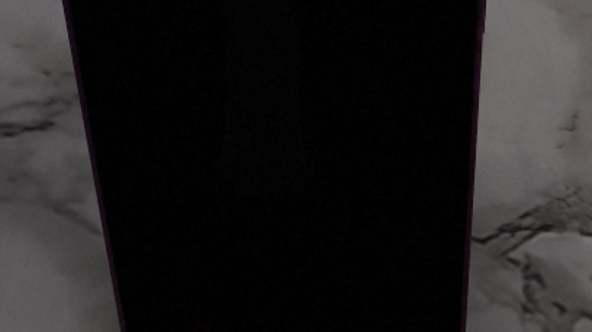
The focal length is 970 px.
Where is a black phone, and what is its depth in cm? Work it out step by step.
Pixel: (234, 39)
Edges: (78, 94), (478, 94)
Span in pixels = 478 − 78 = 400 px
Actual span ≈ 7.1 cm
Depth = focal length × actual span ÷ span in pixels = 970 × 7.1 ÷ 400 = 17.2 cm
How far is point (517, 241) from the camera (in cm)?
29.1
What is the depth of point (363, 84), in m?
0.171
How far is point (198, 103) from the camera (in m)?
0.172
